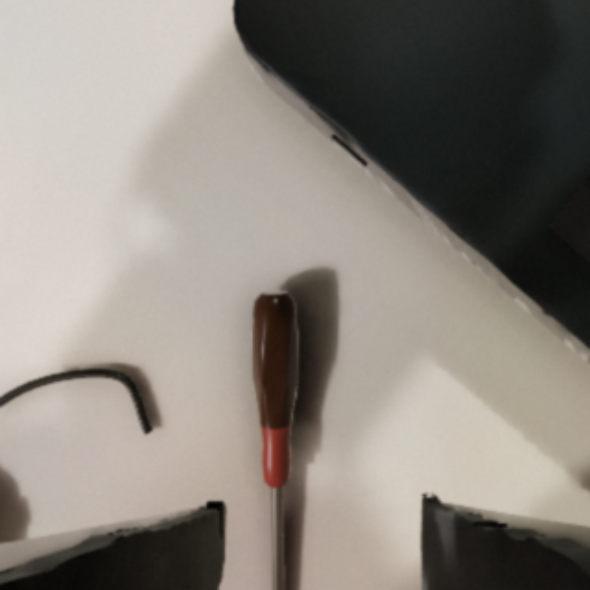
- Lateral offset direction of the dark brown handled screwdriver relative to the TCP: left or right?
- Left
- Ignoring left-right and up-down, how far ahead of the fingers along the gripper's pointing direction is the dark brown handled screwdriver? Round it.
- 0.07 m
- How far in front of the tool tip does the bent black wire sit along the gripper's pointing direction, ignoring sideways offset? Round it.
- 0.08 m
